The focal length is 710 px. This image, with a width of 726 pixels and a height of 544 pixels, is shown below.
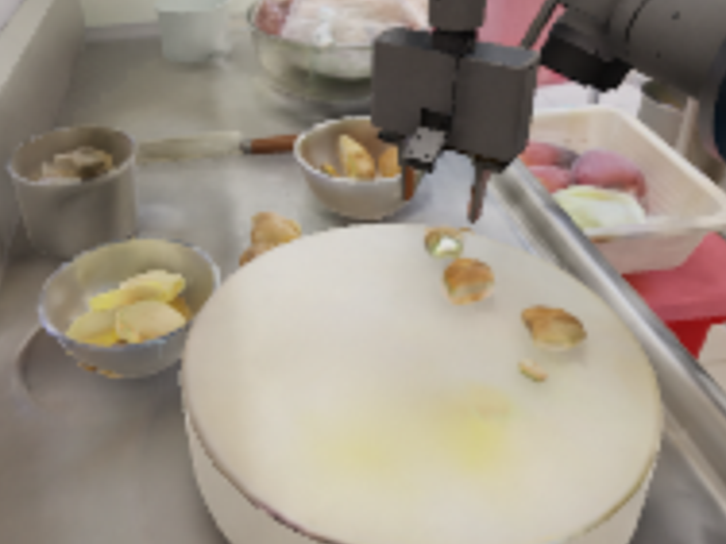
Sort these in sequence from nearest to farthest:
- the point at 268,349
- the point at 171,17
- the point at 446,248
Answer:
the point at 268,349, the point at 446,248, the point at 171,17

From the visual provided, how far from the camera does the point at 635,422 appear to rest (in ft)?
1.855

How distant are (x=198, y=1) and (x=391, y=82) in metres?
0.976

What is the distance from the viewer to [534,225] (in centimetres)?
89.0

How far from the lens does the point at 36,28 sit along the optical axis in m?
1.053

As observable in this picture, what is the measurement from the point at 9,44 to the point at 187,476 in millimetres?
712

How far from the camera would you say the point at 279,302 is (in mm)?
655

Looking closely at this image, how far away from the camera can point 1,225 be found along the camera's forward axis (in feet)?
2.692

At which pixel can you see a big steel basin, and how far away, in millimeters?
[337, 71], 1132 millimeters

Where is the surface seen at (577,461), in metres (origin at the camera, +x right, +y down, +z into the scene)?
(0.141, 0.124, 0.536)

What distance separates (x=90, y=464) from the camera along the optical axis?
1.985 ft

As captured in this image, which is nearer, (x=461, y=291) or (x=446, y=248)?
(x=461, y=291)

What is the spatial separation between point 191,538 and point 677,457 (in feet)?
1.300

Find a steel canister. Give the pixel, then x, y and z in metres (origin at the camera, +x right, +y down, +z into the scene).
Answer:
(75, 229), at (-0.344, -0.052, 0.807)

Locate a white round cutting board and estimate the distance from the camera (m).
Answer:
(291, 399), 0.566 m

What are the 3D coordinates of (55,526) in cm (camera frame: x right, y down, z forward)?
(-24.3, 19.5, 55.9)

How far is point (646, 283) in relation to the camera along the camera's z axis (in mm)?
1224

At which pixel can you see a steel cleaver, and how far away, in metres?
(183,148), 1.046 metres

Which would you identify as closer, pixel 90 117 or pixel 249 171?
pixel 249 171

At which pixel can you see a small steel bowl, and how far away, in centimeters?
(133, 256), 74.9 centimeters

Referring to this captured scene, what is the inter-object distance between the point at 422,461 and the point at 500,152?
25.1 cm

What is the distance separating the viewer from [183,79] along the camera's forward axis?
1.292 meters
